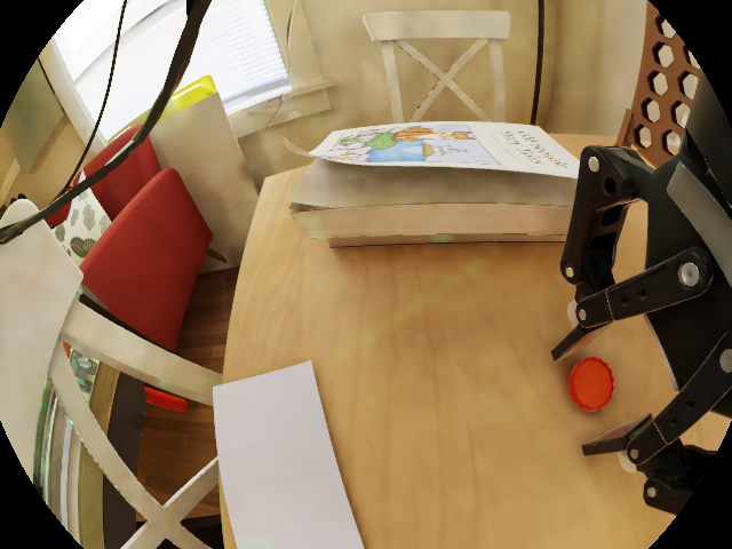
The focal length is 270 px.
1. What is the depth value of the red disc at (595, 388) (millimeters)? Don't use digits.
one hundred three millimetres
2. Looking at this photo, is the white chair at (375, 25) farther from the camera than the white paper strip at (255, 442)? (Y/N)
Y
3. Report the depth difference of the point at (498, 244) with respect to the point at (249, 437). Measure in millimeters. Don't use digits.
fifty-two millimetres
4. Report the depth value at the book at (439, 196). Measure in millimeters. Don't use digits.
one hundred forty-four millimetres
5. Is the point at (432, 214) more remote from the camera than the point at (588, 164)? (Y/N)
Y
